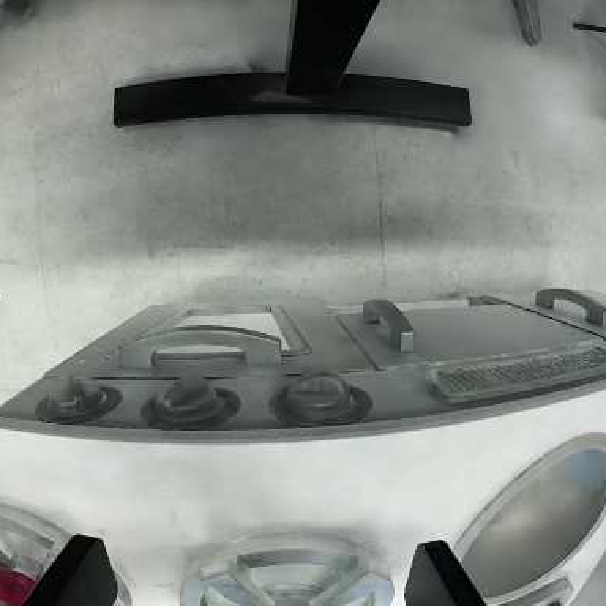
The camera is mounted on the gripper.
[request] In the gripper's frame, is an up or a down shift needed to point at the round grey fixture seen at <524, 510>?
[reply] down
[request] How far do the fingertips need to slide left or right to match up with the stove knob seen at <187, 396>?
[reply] 4.4 centimetres left
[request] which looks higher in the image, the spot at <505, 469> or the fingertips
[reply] the spot at <505, 469>
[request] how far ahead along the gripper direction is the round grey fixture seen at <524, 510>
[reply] about 14.5 centimetres
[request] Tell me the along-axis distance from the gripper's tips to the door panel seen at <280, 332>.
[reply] about 30.8 centimetres
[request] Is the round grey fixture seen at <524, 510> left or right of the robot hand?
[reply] right
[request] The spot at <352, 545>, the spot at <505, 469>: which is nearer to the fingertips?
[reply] the spot at <352, 545>
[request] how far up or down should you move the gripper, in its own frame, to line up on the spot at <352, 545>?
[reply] 7.2 centimetres down
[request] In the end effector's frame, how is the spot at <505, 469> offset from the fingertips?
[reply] 13.4 centimetres right, 3.6 centimetres down, 8.2 centimetres forward
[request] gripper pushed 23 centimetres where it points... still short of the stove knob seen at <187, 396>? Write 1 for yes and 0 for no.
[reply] 0
